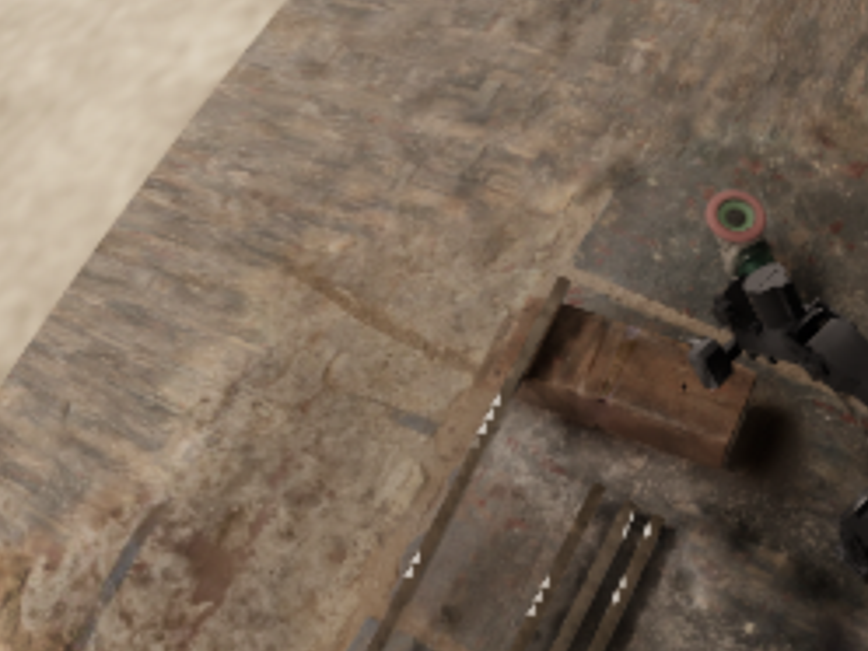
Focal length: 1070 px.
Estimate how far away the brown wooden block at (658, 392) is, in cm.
167.5
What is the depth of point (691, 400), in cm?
160.7
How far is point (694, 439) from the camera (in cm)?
159.9
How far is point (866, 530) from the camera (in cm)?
141.9
